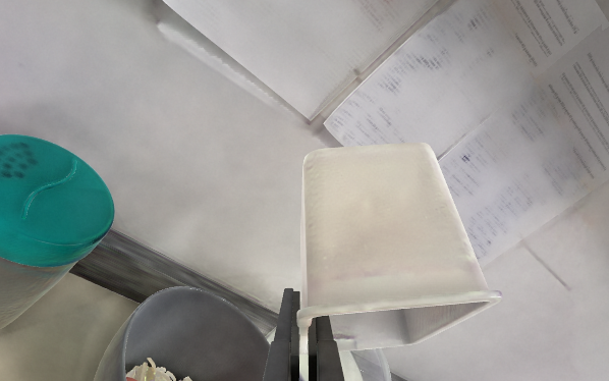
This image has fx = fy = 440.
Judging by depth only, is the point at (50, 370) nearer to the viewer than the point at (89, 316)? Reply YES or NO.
YES
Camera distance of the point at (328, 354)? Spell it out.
fifteen centimetres
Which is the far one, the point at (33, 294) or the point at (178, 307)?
the point at (178, 307)
